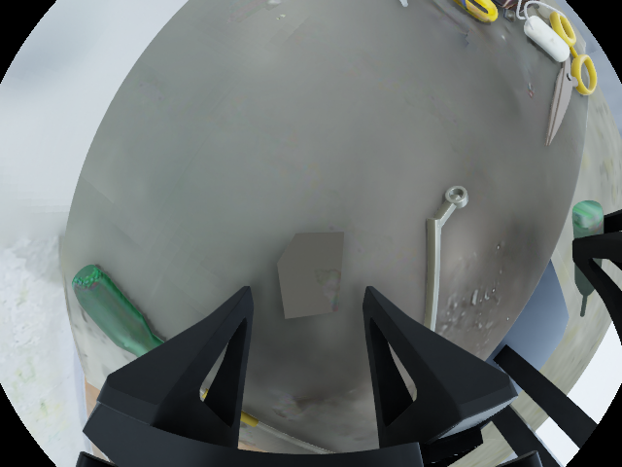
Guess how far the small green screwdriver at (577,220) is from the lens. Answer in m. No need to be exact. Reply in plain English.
Close to 0.07 metres.
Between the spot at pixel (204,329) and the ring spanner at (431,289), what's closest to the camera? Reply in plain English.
Should be the spot at pixel (204,329).
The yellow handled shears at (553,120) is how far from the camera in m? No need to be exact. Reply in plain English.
Maybe 0.11 metres.
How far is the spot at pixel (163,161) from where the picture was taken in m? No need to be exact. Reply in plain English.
That's 0.12 metres.
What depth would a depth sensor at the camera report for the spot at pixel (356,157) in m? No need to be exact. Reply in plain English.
Looks like 0.12 metres.
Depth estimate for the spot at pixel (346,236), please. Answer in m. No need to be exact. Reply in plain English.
I'd estimate 0.13 metres.
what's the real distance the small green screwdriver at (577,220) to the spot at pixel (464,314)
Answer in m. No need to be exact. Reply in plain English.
They're about 0.10 metres apart.
